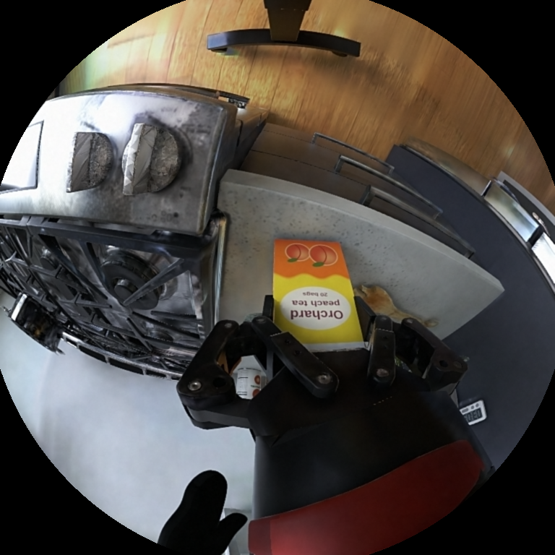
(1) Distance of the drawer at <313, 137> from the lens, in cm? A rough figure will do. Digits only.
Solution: 54
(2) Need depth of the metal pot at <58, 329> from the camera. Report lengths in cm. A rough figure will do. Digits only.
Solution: 32
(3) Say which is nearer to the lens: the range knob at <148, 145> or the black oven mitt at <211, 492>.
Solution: range knob
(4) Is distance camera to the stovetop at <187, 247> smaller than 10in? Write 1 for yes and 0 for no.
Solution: 1
